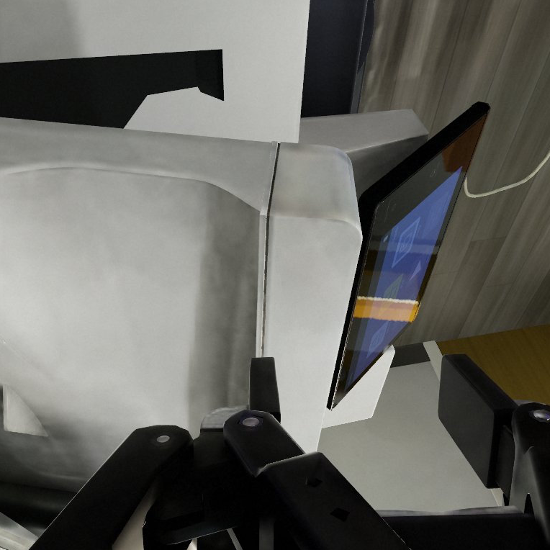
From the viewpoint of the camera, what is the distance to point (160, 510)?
0.359 feet

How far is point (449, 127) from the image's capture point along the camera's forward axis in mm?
429

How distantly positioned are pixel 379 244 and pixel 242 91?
15.6 cm

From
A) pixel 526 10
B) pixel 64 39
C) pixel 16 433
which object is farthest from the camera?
pixel 526 10

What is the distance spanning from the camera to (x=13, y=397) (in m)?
0.31

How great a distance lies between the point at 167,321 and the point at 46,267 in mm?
56

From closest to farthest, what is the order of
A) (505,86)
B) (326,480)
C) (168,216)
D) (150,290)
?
(326,480)
(168,216)
(150,290)
(505,86)

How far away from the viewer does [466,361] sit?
157 mm

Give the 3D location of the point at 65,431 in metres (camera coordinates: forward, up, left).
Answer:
(0.355, -0.102, 0.137)

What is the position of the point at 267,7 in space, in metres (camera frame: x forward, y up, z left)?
(0.294, 0.144, 0.004)

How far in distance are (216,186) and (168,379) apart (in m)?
0.14

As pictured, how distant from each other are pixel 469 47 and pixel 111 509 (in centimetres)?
164.6

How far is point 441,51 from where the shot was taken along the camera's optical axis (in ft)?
4.86

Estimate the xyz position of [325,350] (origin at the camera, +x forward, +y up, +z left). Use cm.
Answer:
(21.3, -2.9, -2.0)

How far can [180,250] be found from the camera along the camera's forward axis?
200 millimetres

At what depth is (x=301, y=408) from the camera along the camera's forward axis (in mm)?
246

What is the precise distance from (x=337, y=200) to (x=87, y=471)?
329 mm

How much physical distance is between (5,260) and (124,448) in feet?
0.39

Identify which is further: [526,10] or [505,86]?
[505,86]

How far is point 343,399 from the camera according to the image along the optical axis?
2.251 feet

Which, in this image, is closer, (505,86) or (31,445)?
(31,445)

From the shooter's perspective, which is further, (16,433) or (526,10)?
(526,10)

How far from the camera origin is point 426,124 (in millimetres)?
1655
